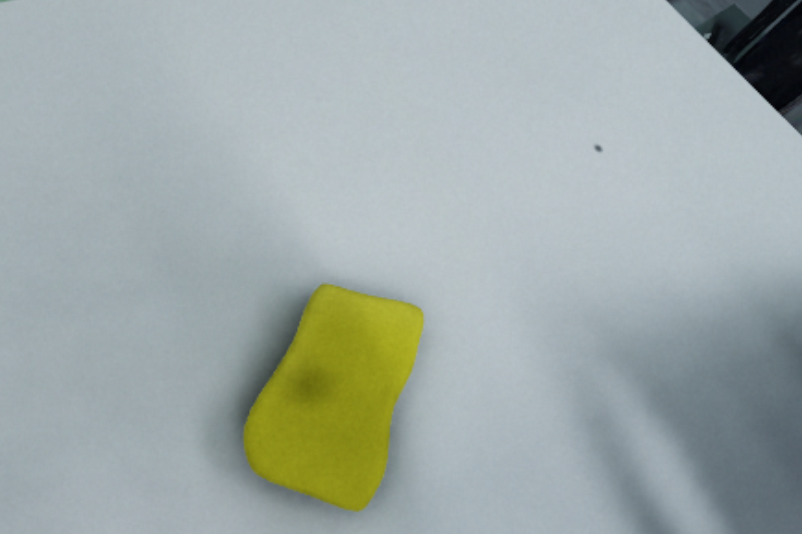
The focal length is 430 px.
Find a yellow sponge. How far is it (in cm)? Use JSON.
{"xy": [333, 412], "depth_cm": 18.8}
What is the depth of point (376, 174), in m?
0.260
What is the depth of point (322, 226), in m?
0.241
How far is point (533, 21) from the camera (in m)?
0.339
